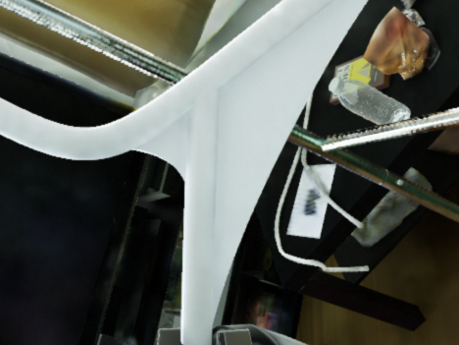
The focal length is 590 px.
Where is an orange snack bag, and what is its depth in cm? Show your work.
Position in the image: (397, 41)
Opposite edges: (375, 30), (423, 64)
Span in pixels = sqrt((423 - 375)^2 + (64 - 30)^2) = 59 px
True span: about 12.7 cm
Distance from the camera = focal length * true span / span in pixels = 590 * 12.7 / 59 = 127.0 cm
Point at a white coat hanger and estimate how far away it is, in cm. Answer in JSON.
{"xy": [239, 138], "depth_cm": 12.3}
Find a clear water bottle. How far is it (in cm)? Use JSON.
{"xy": [385, 108], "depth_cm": 124.6}
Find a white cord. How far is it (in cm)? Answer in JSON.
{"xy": [301, 261], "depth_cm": 141.5}
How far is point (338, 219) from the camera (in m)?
1.361
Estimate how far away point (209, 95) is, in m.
0.121
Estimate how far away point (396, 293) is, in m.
1.710
